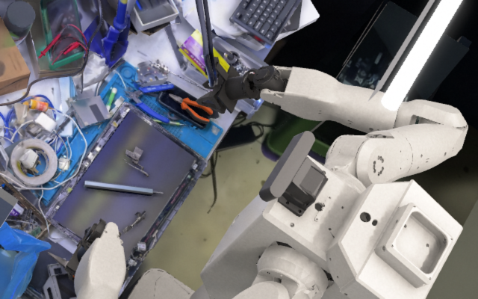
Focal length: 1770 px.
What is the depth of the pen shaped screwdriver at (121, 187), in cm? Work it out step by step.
Physical size ~ 20.5 cm
Edge pixels: (83, 183), (163, 193)
Size in the image = sqrt((163 - 83)**2 + (193 - 183)**2) = 81 px
Distance = focal length * physical size / size in the image = 1770 * 20.5 / 81 = 448.0 cm
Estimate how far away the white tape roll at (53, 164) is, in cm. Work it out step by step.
Physical size ~ 11.7 cm
Edge pixels: (16, 145), (50, 179)
Size in the image = sqrt((50 - 16)**2 + (179 - 145)**2) = 48 px
Distance = focal length * physical size / size in the image = 1770 * 11.7 / 48 = 431.4 cm
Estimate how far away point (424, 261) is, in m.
3.673
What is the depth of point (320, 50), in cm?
540.2
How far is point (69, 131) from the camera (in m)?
4.374
